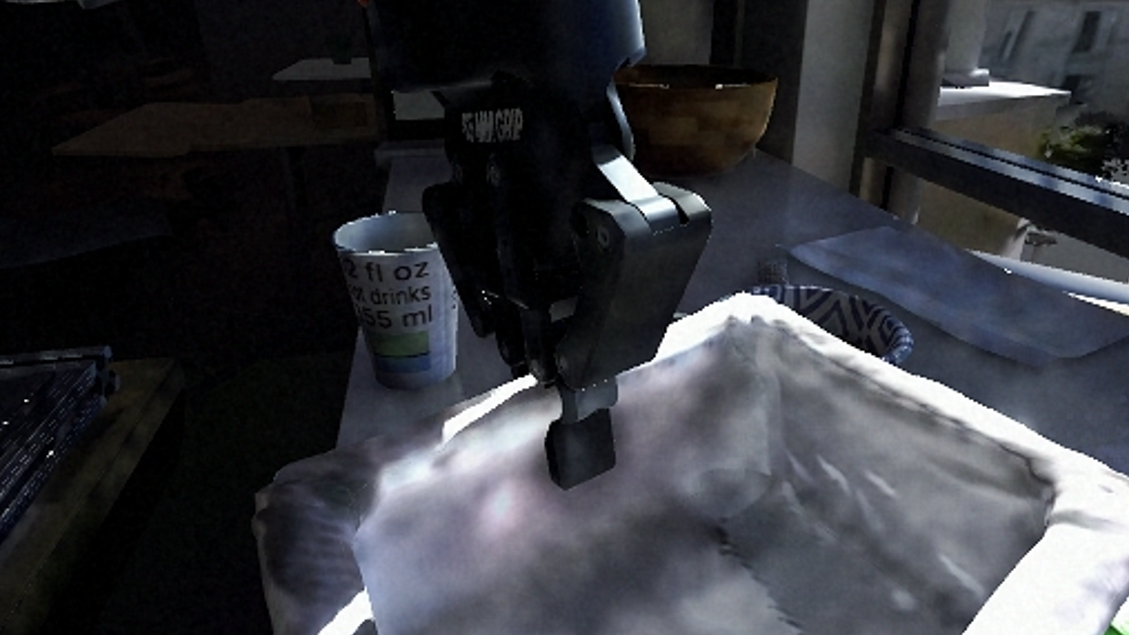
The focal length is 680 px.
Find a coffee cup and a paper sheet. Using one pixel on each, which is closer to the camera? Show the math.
Coffee cup: pixel (410, 354), depth ≈ 48.7 cm
Paper sheet: pixel (1038, 311), depth ≈ 61.8 cm
Compare the depths: 48.7 < 61.8
Closer: coffee cup
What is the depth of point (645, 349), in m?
0.188
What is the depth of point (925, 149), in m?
1.006
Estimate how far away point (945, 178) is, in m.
0.972
